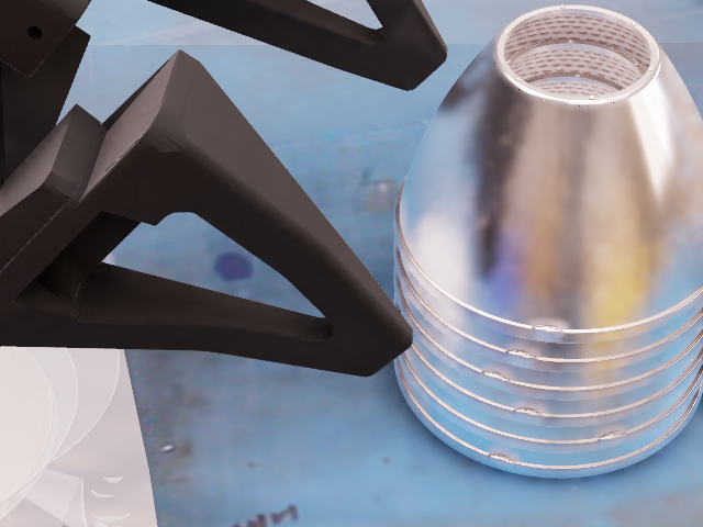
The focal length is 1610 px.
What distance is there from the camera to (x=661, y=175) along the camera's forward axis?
0.307 m

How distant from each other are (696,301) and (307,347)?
0.080 metres

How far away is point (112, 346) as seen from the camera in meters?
0.296

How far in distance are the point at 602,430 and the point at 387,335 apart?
0.063 meters

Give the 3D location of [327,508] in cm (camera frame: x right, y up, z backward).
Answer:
(-0.5, -5.2, -34.2)

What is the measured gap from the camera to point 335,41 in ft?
1.215

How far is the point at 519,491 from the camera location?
1.129ft

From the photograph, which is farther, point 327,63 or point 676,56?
point 676,56

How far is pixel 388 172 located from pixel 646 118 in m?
0.126

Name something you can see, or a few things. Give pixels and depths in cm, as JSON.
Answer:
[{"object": "stacked reflector", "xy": [529, 205], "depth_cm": 30.6}]

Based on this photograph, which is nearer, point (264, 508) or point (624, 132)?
point (624, 132)

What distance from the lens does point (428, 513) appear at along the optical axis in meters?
0.340

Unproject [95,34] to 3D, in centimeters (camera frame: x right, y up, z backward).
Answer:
(-7.5, 6.7, -46.8)

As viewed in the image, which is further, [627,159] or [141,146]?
[627,159]

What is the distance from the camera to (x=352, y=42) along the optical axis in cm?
37.0

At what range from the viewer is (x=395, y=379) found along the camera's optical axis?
0.368 meters

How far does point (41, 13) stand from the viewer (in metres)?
0.256

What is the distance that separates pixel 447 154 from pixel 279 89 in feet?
0.453
